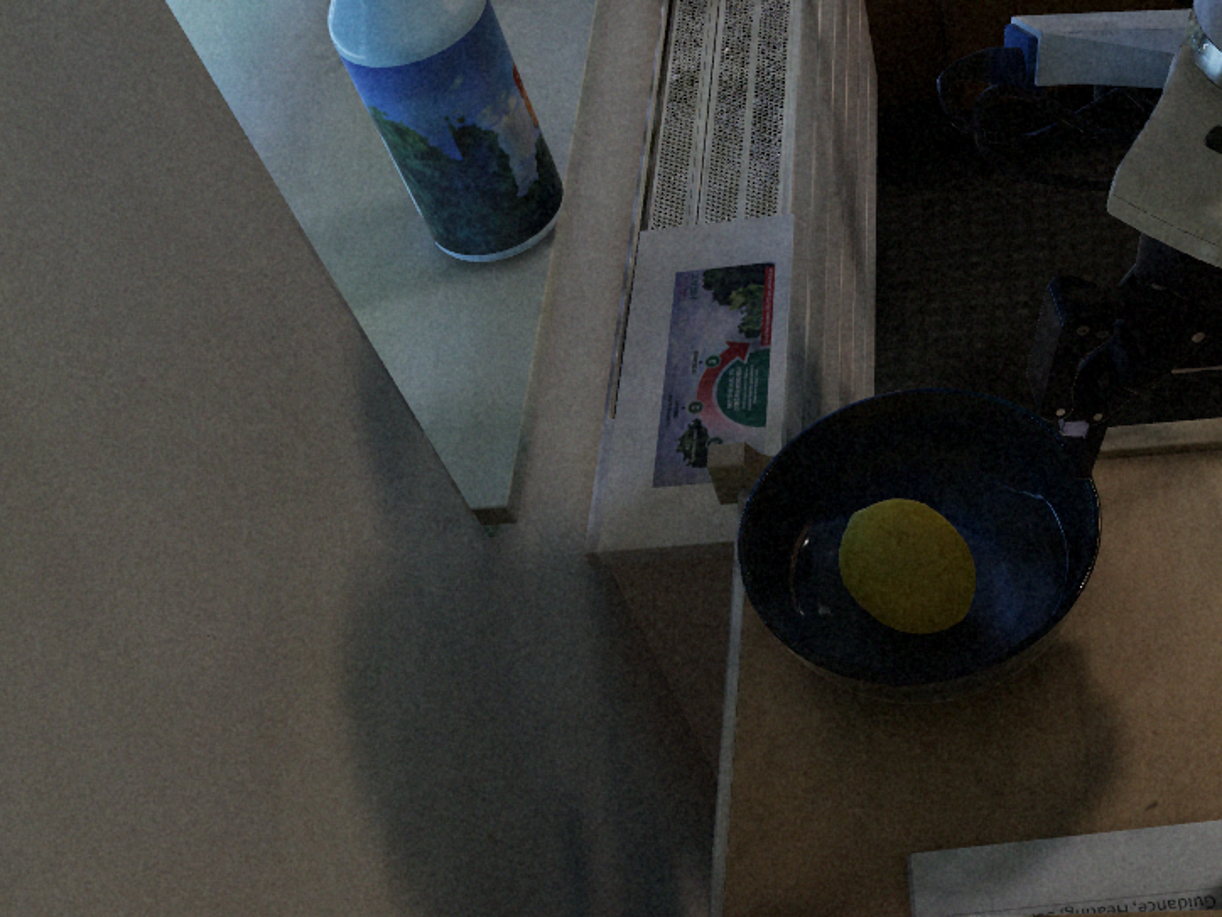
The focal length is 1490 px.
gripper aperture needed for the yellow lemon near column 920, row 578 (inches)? ~2.7in
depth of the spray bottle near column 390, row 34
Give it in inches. ~30.3in
